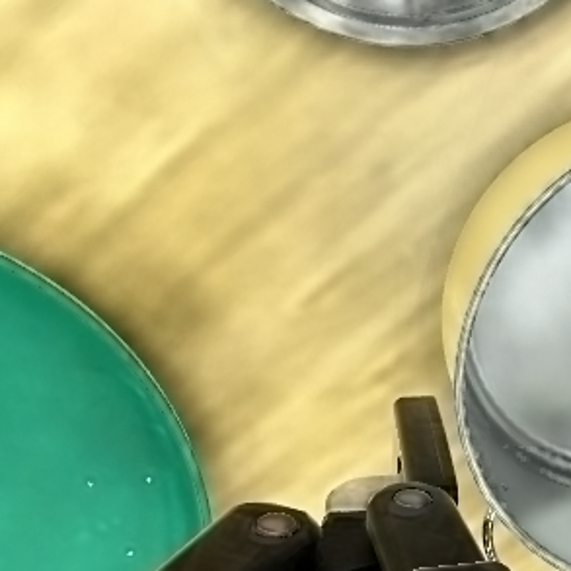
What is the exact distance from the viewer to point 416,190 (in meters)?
0.253

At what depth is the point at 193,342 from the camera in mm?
268

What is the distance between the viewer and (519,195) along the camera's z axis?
0.213 m

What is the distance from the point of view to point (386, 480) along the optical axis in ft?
0.450

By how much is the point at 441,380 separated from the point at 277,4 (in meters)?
0.111

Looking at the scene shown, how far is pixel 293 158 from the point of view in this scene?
0.253m

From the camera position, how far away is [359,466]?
0.906 ft

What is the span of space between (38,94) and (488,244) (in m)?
0.121

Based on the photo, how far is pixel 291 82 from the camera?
248mm

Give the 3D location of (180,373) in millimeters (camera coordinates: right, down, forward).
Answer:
(-29, 25, 271)

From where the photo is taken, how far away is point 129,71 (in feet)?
0.818

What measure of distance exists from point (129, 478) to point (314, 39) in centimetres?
13.4

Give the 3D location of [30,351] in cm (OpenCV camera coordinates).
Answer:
(-6.9, 1.9, 26.9)

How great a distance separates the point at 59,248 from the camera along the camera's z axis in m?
0.263

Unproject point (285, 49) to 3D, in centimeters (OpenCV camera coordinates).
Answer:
(0.1, -5.9, 24.5)
